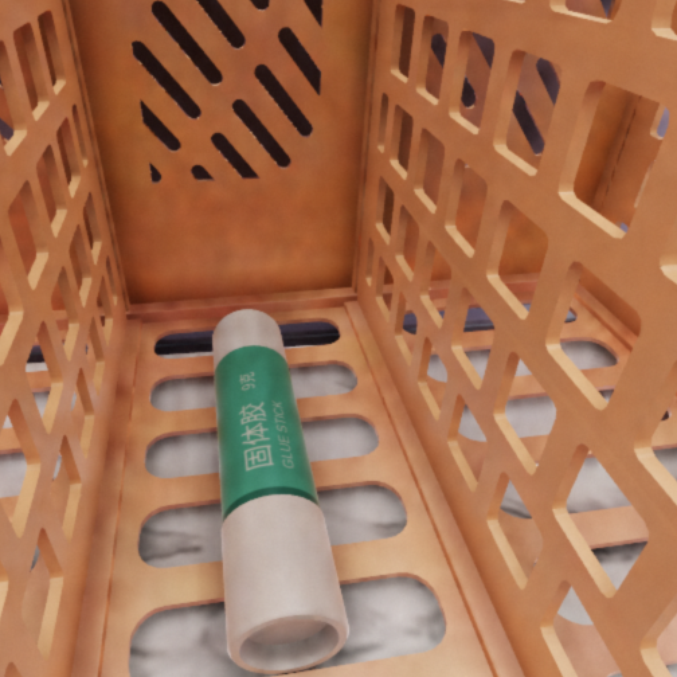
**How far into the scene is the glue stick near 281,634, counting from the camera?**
9.8 centimeters

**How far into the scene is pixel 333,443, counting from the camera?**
15.0 centimeters

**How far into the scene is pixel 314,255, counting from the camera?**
18.9 centimeters

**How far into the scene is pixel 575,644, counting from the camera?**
10.8 centimeters

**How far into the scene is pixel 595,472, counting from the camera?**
14.8 centimeters

